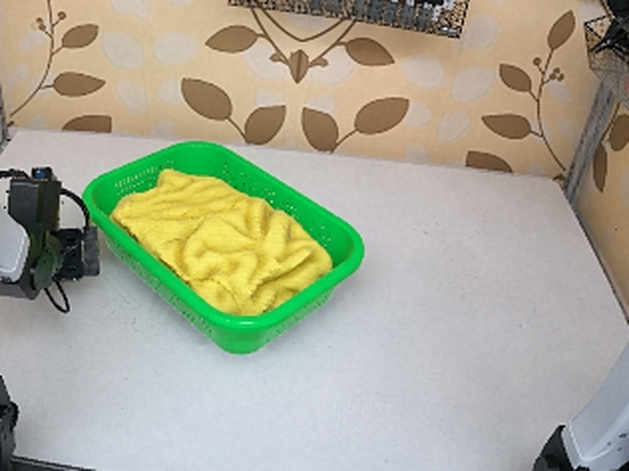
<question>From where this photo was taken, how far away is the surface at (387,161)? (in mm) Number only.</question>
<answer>1205</answer>
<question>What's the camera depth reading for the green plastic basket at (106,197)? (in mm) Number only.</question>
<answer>897</answer>
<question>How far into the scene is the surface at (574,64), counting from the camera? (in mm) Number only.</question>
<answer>1114</answer>
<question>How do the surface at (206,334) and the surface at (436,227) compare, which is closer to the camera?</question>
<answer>surface at (206,334)</answer>
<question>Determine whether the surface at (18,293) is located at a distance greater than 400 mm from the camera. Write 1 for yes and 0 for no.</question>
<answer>1</answer>
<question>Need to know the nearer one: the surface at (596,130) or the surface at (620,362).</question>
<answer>surface at (620,362)</answer>
